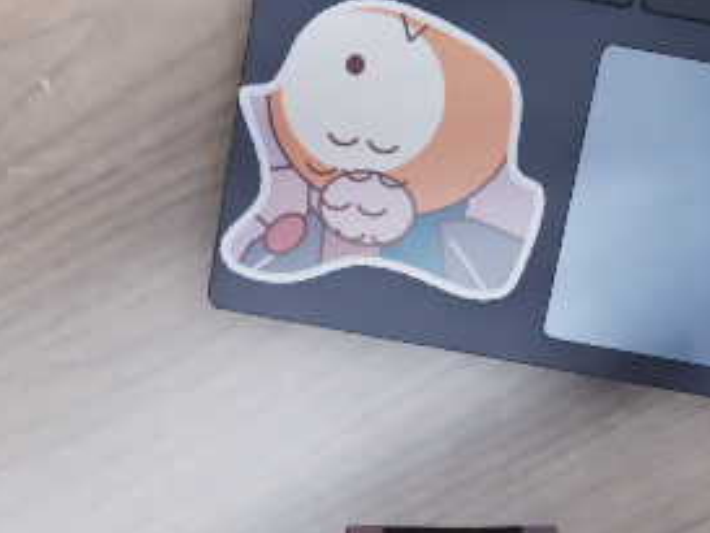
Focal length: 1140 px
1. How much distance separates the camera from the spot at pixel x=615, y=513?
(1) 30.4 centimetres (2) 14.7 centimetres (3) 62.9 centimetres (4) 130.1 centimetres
1
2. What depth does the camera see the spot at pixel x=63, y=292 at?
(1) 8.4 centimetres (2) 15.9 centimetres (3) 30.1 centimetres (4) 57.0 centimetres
3
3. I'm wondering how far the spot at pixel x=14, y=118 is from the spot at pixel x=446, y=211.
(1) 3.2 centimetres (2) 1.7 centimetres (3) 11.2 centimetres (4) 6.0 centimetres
3
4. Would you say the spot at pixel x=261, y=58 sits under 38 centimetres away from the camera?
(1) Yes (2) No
1
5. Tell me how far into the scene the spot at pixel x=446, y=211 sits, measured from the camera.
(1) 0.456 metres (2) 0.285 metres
2
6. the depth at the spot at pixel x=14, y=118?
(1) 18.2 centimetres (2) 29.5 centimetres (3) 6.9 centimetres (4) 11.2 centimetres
2
